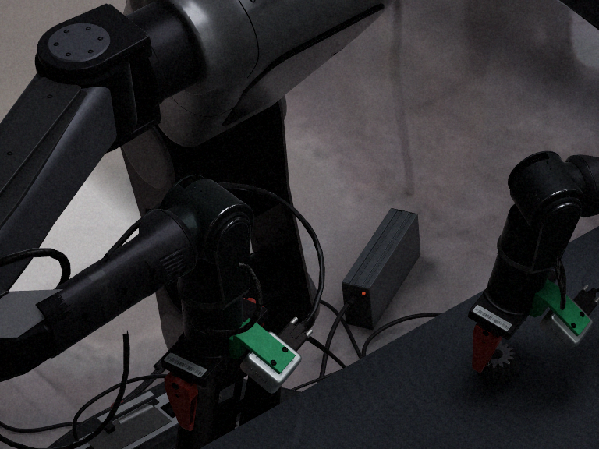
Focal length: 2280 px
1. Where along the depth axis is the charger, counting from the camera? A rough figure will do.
3.9 m
